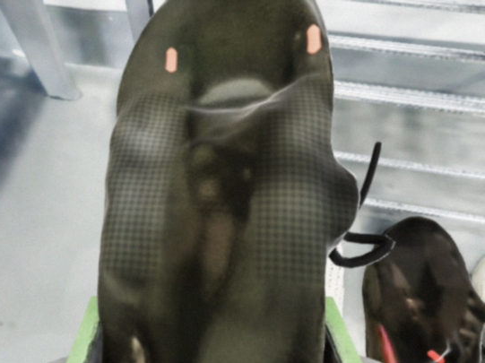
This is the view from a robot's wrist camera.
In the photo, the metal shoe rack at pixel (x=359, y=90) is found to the right of the gripper.
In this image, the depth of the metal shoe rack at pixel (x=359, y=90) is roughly 269 millimetres.
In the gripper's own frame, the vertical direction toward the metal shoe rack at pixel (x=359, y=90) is up.
